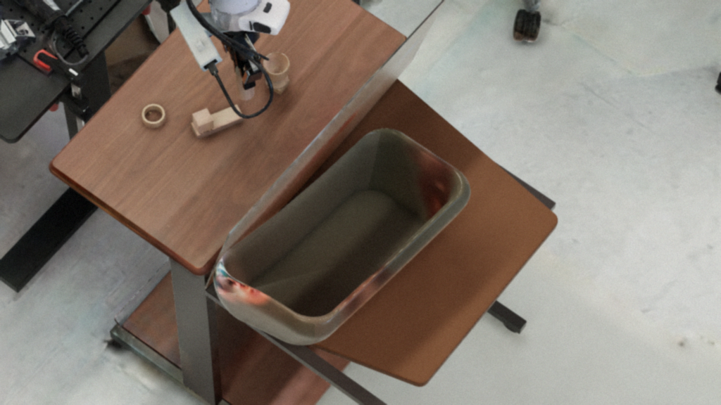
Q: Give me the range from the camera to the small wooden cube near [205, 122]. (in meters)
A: It's 4.51 m away.
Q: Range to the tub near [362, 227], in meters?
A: I'd estimate 4.62 m.
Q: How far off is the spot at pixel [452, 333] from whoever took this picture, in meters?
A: The camera is 4.54 m from the spot at pixel [452, 333].
